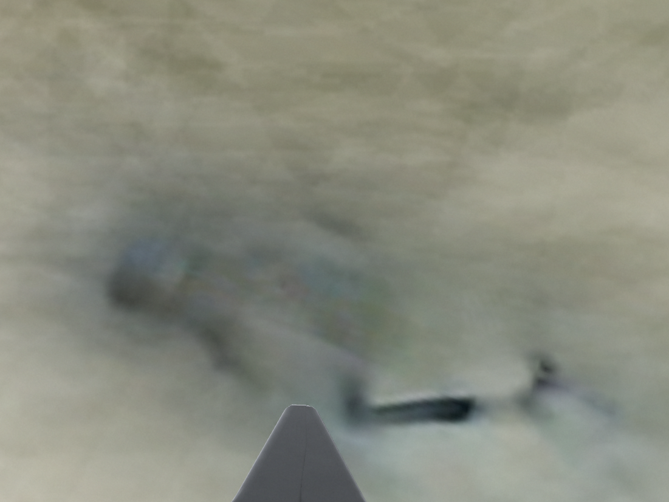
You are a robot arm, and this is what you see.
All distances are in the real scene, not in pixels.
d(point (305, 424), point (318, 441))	6 mm
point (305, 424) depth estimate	104 mm
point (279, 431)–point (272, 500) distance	21 mm
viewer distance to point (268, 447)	95 mm
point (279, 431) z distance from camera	101 mm
